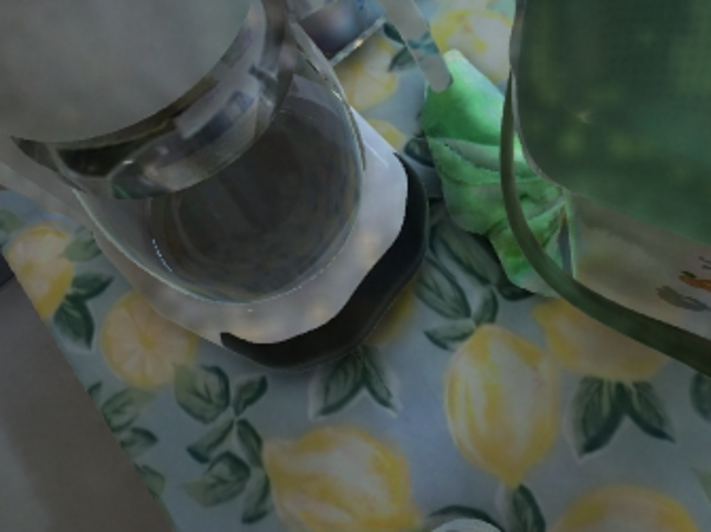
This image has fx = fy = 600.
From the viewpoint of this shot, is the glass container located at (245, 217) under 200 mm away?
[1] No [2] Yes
1
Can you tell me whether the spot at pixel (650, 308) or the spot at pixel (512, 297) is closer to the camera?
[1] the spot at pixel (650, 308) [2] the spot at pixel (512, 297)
1
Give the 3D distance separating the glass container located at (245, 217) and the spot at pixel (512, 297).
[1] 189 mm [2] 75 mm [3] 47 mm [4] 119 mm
1
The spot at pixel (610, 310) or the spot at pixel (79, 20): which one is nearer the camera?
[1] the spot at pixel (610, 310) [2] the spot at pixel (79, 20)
2
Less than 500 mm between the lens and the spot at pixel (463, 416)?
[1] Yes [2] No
1
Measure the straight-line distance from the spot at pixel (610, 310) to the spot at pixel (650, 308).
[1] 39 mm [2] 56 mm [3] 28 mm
2
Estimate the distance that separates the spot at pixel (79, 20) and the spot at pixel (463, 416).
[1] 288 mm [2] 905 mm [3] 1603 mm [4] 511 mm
1
